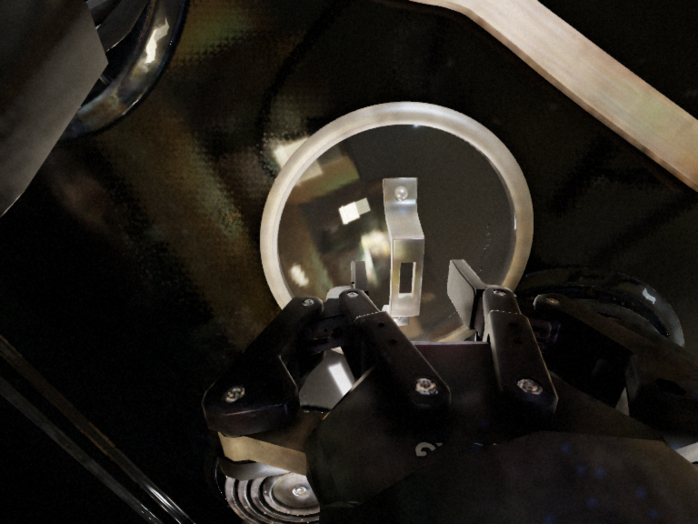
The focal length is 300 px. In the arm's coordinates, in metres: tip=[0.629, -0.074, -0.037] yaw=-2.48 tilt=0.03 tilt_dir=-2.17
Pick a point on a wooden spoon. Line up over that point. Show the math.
Wooden spoon: at (603, 93)
Spot straight below the gripper: (400, 264)
Error right in the image ≈ 0.109 m
Error up in the image ≈ 0.094 m
Image right, in the arm's axes = (cos(yaw), sin(yaw)) = (cos(-2.48), sin(-2.48)) = (-0.789, -0.614)
Image up, in the arm's axes = (-sin(yaw), cos(yaw)) = (0.614, -0.789)
Move = error right × image right + error up × image up = 0.109 × (-0.789, -0.614) + 0.094 × (0.614, -0.789) = (-0.028, -0.141) m
New position = tip + move = (0.629, -0.074) + (-0.028, -0.141) = (0.601, -0.215) m
Length of the move = √((-0.028)² + (-0.141)²) = 0.144 m
Lined up before the move (within 0.02 m)? 0.144 ≥ 0.02, so no
